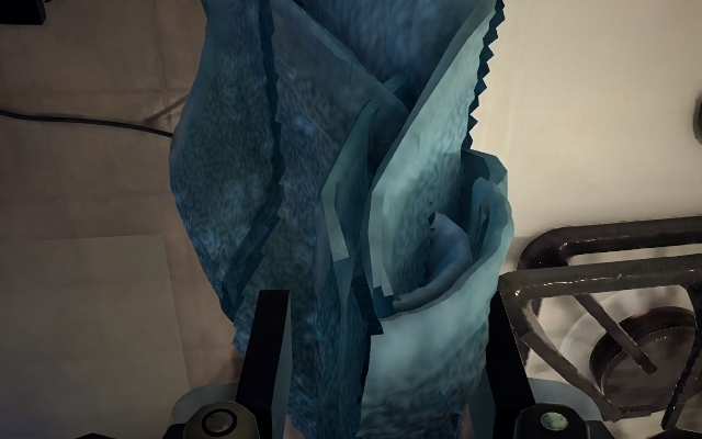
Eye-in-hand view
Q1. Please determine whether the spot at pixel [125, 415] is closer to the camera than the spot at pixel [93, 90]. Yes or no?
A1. no

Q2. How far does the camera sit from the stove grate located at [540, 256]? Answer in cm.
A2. 37.7 centimeters

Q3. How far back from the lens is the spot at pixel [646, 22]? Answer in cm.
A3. 31.5 centimeters

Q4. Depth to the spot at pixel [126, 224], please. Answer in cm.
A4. 144.8 centimeters

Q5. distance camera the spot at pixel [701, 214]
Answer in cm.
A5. 39.0 centimeters

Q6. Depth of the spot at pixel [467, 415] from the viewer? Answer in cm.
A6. 40.3 centimeters

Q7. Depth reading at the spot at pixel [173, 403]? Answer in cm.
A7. 179.2 centimeters

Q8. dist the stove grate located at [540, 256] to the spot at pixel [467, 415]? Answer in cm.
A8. 10.1 centimeters

